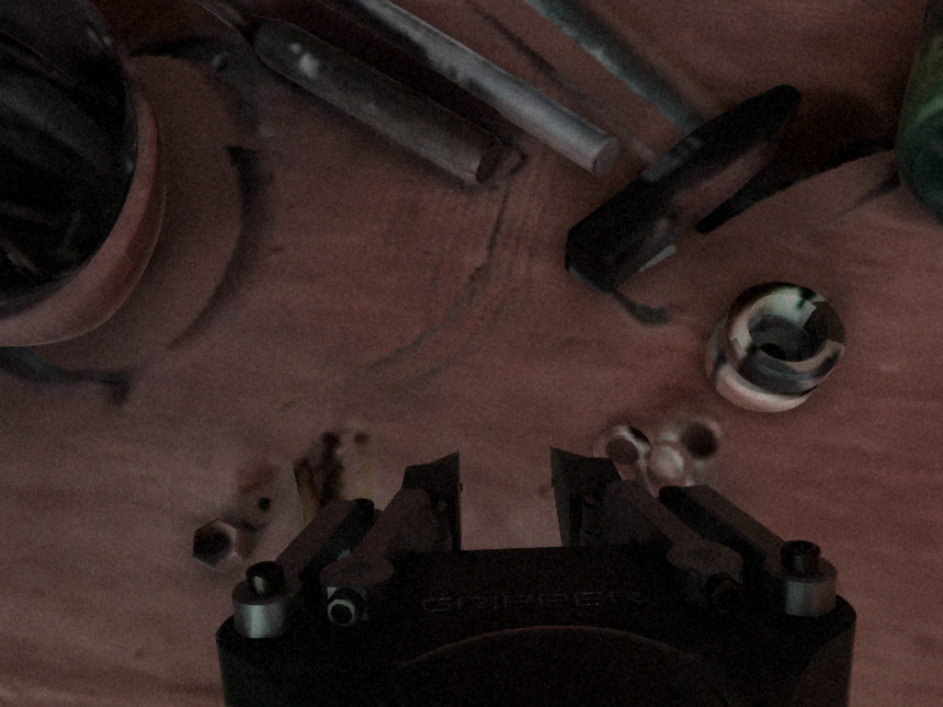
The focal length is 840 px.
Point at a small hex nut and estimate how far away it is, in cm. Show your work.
Pixel: (212, 535)
Edge pixels: (194, 532), (245, 560)
Size in pixels = √((245 − 194)² + (560 − 532)²) = 58 px
Physical size ≈ 1.8 cm
Depth = focal length × physical size ÷ size in pixels = 840 × 1.8 ÷ 58 = 26.1 cm
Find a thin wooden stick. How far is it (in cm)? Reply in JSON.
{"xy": [306, 480], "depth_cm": 26.9}
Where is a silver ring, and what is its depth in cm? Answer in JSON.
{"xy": [731, 381], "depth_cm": 27.6}
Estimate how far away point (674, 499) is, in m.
0.157
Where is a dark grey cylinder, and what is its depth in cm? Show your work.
Pixel: (429, 122)
Edge pixels: (334, 105), (360, 61)
Size in pixels = √((360 − 334)² + (105 − 61)²) = 51 px
Physical size ≈ 1.9 cm
Depth = focal length × physical size ÷ size in pixels = 840 × 1.9 ÷ 51 = 31.3 cm
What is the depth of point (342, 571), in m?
0.125
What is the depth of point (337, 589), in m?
0.121
